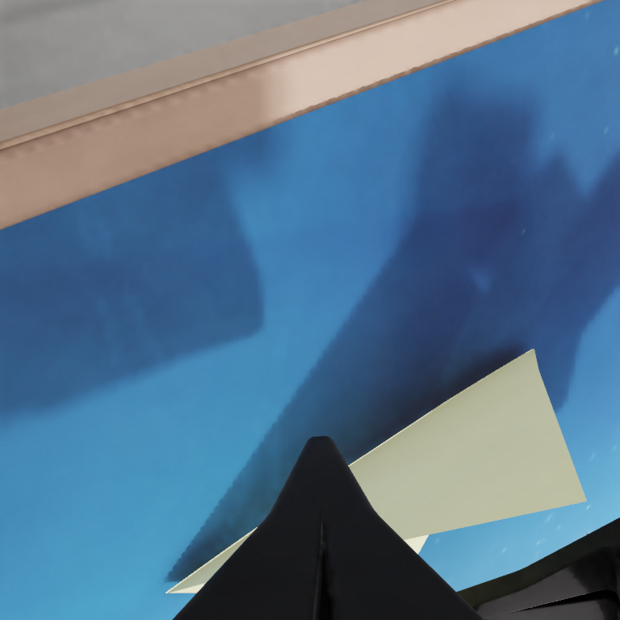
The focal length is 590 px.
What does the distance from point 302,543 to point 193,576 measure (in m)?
0.096

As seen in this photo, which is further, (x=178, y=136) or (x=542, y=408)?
(x=542, y=408)

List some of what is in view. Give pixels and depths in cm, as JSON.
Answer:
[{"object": "yellow folded paper triangle", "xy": [405, 478], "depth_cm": 16.1}]

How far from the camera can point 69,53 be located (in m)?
0.766

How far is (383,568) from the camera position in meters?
0.069

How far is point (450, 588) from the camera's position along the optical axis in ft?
0.212

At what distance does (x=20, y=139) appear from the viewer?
0.098m

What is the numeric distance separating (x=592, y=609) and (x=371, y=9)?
0.641ft

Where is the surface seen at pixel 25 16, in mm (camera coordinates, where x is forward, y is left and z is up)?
(722, 347, 358)

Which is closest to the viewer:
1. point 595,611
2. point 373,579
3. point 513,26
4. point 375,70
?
point 373,579

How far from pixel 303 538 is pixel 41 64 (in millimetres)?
830

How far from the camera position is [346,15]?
0.468ft

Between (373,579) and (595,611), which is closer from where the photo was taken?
(373,579)

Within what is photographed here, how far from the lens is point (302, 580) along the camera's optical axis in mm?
67

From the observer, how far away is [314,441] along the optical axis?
0.112 metres

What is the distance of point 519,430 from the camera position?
0.162 metres

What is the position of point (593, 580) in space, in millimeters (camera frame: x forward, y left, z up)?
(193, -92, -88)
